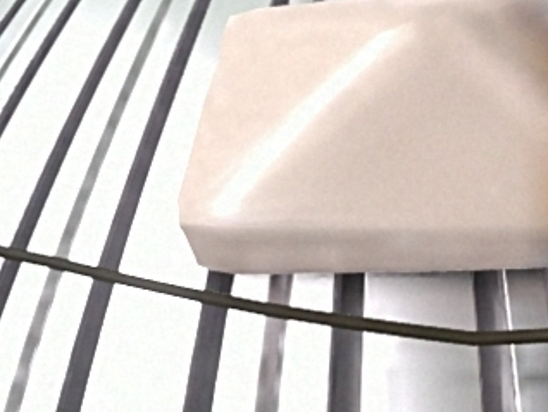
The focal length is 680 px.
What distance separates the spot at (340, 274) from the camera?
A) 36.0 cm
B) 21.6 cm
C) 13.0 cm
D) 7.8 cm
B
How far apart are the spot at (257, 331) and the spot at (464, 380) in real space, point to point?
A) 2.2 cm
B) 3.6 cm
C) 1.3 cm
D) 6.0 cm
D
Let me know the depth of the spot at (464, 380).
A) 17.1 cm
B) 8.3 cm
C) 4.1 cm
A
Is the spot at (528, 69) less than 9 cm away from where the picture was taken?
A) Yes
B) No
B
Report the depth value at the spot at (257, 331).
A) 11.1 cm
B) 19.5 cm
B
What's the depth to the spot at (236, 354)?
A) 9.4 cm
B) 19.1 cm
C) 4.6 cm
B
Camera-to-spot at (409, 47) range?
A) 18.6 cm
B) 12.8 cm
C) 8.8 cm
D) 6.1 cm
A
